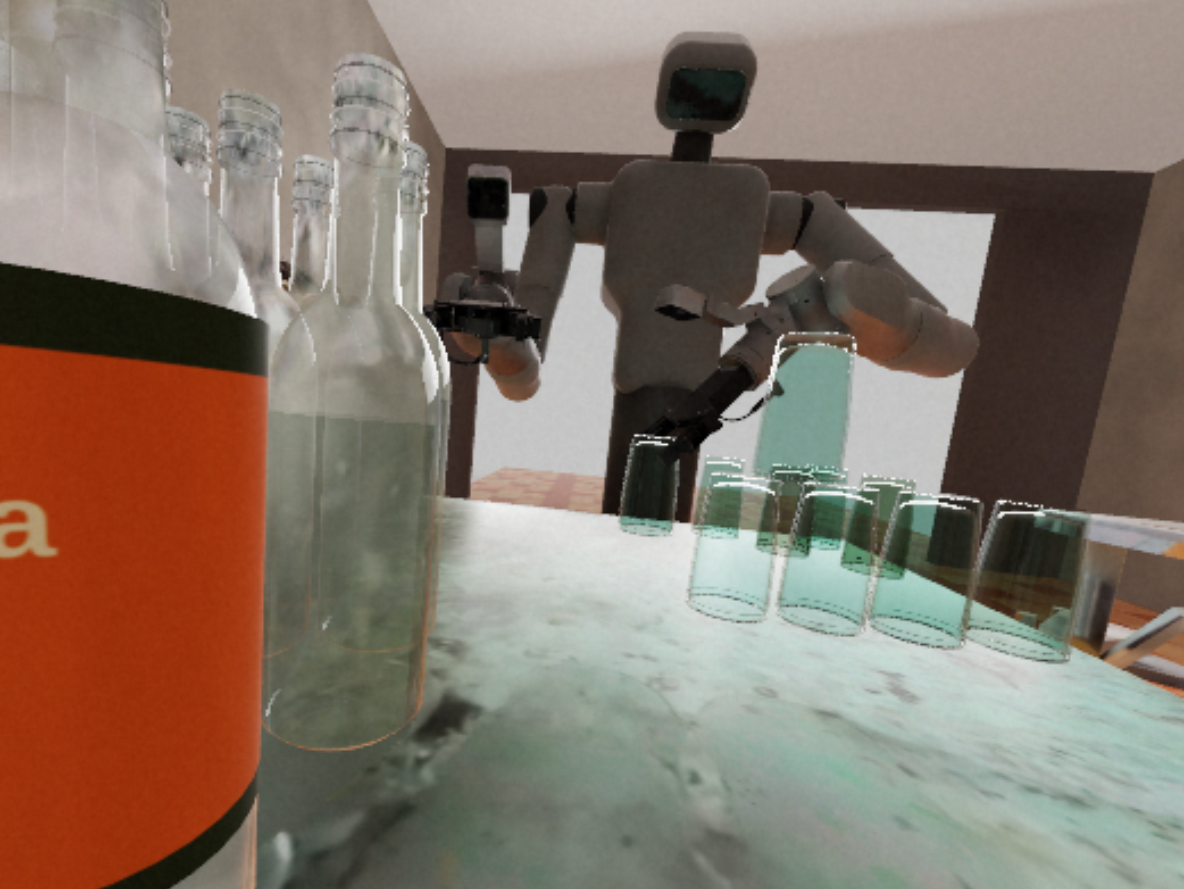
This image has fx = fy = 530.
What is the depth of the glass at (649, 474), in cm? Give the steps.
True span ≈ 11.2 cm
Opposite edges: (645, 536), (653, 436)
Span in pixels = √((653 - 645)² + (536 - 436)²) = 100 px
Distance = focal length × true span / span in pixels = 530 × 11.2 / 100 = 59.4 cm
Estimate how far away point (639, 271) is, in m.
0.880
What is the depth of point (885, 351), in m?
0.698
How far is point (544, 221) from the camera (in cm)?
93.4
